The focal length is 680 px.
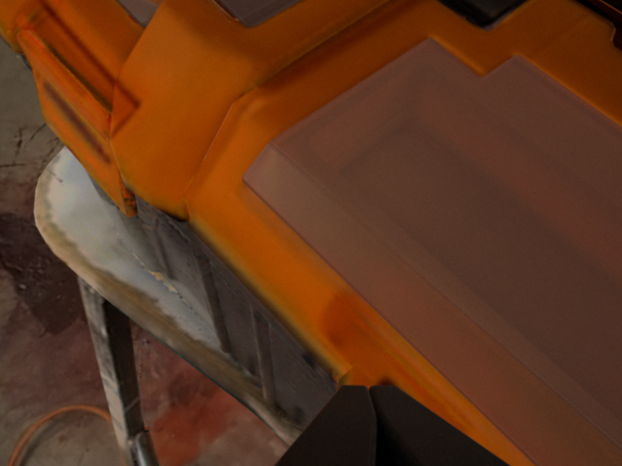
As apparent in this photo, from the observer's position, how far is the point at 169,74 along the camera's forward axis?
19.1 cm

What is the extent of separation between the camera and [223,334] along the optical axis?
314mm

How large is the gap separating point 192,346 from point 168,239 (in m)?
0.076

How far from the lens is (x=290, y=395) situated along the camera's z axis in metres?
0.290

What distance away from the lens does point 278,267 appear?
178mm

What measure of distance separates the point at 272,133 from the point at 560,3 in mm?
98

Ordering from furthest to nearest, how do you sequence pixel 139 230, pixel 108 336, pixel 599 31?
pixel 108 336
pixel 139 230
pixel 599 31

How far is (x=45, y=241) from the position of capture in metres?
0.383

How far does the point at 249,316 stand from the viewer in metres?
0.257

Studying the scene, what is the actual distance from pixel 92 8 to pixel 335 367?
0.134m

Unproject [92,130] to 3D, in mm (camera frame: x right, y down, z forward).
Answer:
(-70, -33, 217)

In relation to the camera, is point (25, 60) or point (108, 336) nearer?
point (25, 60)

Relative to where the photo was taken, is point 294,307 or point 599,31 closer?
point 294,307

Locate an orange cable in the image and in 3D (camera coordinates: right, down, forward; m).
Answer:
(11, 462), at (-0.419, 0.322, 0.951)

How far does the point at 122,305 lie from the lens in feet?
1.184

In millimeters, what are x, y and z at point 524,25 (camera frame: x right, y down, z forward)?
(62, -60, 198)

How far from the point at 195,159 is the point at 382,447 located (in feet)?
0.398

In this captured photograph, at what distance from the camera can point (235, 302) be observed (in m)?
0.261
